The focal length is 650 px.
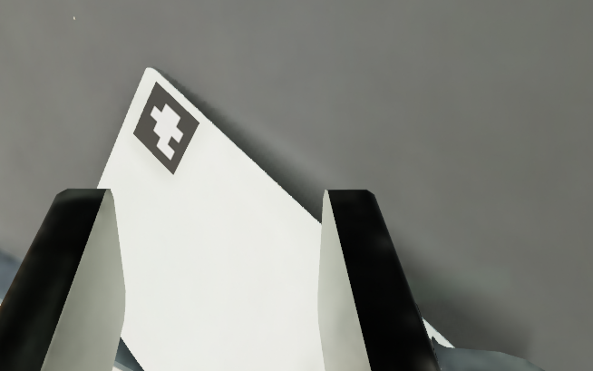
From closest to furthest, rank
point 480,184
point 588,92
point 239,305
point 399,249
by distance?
point 588,92 → point 480,184 → point 399,249 → point 239,305

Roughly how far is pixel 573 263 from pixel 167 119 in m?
0.110

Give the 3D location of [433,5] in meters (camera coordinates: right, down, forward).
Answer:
(0.028, -0.036, 0.133)

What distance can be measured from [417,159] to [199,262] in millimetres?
75

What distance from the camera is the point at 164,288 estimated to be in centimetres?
20.2

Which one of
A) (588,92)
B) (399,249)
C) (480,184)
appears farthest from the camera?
(399,249)

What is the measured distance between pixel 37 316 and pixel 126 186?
5.70 inches

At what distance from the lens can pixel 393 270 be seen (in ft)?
0.225

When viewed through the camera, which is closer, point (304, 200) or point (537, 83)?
point (537, 83)

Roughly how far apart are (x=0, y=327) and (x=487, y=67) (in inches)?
4.14

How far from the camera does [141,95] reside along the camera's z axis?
189mm

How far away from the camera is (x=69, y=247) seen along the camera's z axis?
70 millimetres

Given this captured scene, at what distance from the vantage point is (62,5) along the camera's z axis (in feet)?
0.648

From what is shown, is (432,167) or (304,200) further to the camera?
(304,200)

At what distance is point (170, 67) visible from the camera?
0.598ft

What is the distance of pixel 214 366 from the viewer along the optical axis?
7.78 inches

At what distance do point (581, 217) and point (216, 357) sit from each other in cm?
11.1

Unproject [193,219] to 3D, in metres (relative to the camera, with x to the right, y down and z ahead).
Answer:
(-0.030, 0.010, 0.188)

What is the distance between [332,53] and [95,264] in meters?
0.092

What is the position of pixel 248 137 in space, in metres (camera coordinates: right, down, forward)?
(-0.013, -0.013, 0.177)

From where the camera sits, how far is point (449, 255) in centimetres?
15.8

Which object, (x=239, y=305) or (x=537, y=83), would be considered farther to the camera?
(x=239, y=305)

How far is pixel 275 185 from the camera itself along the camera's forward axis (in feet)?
0.556
